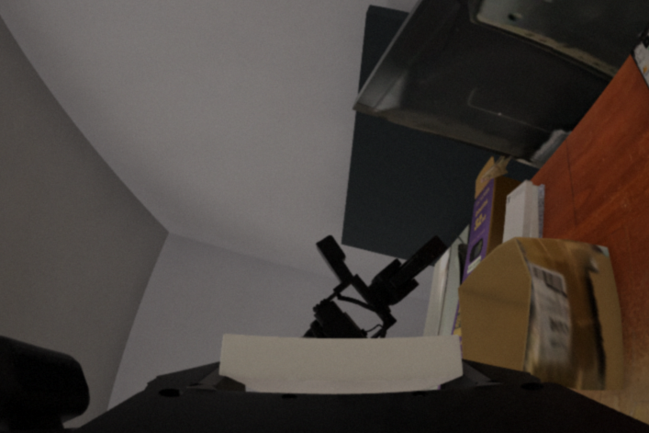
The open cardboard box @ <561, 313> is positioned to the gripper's right.
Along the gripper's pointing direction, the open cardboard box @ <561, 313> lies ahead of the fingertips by 126 mm.
